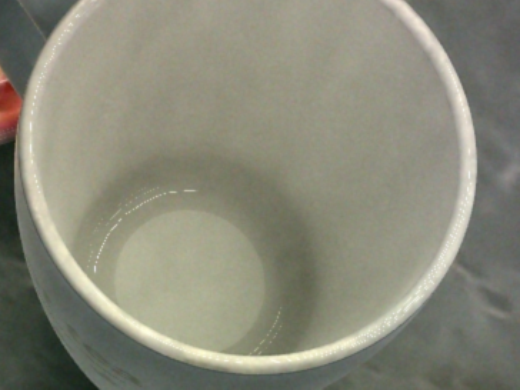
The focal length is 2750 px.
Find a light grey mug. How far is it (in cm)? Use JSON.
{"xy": [249, 213], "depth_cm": 49.1}
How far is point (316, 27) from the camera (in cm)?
44.1
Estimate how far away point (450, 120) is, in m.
0.42
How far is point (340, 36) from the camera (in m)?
0.44
